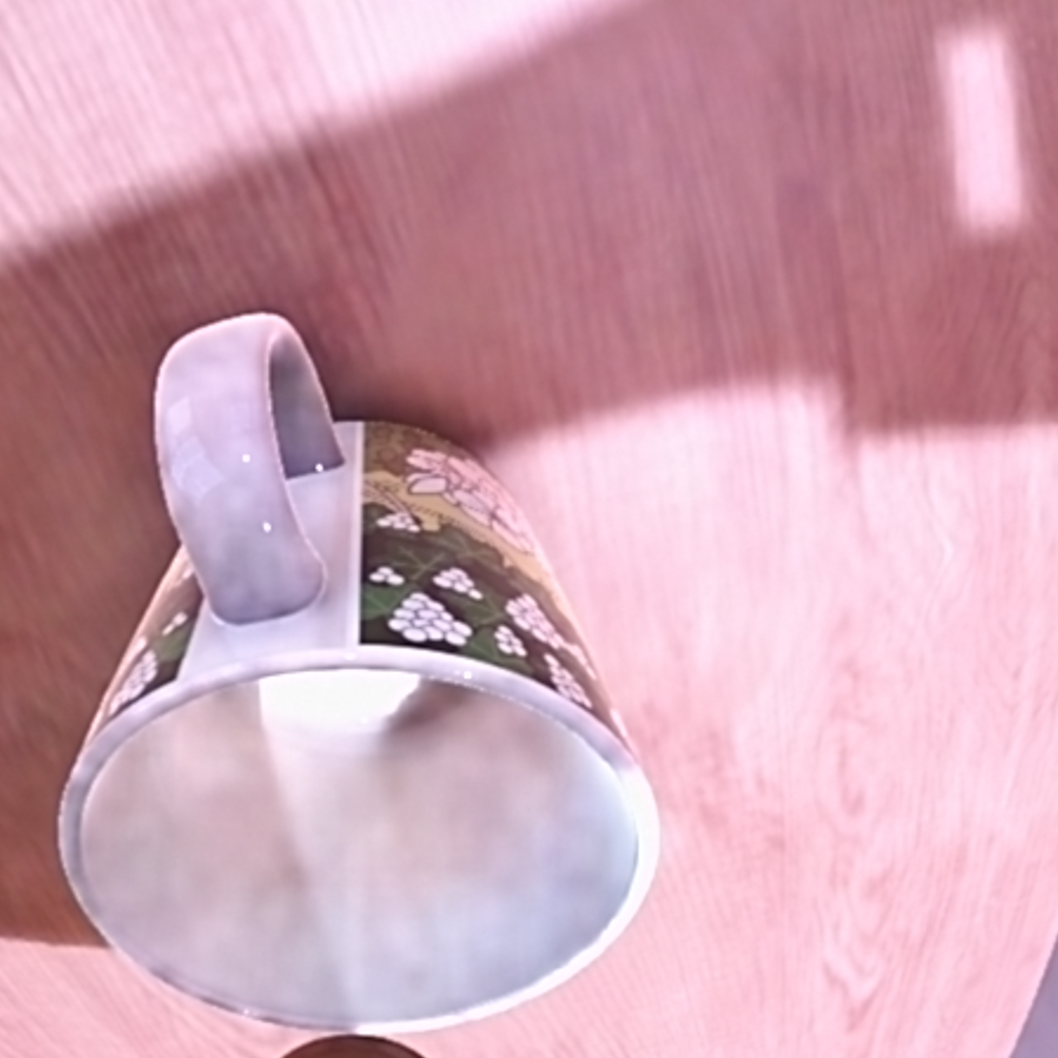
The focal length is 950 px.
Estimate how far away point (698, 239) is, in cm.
16.1
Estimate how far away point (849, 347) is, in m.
0.171
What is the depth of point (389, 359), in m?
0.171
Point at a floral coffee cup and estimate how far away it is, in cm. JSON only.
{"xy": [316, 658], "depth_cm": 10.3}
